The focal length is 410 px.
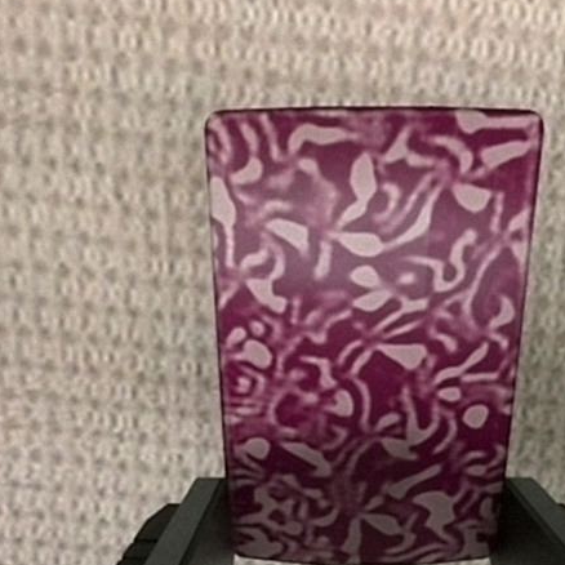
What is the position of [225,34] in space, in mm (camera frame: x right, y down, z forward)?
(-16, -76, 138)

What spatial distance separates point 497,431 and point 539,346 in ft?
0.25

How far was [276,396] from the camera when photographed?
0.08 metres

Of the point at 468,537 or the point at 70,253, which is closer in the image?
the point at 468,537

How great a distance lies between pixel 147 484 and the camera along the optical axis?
0.491 ft

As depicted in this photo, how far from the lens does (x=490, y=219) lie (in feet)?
0.22

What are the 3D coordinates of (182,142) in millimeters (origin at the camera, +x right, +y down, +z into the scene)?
(-30, -43, 141)

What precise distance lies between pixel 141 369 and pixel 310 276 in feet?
0.32

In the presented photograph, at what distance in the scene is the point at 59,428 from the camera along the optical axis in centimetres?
15.2

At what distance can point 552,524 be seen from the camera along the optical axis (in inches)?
2.41

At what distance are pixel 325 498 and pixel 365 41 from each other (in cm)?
13.1

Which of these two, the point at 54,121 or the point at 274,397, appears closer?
the point at 274,397

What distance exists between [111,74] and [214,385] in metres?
0.10

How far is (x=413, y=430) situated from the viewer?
7.3 centimetres

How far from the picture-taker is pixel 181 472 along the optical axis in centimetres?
14.8

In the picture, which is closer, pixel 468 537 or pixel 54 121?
pixel 468 537

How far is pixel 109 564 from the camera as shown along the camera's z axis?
0.502 feet
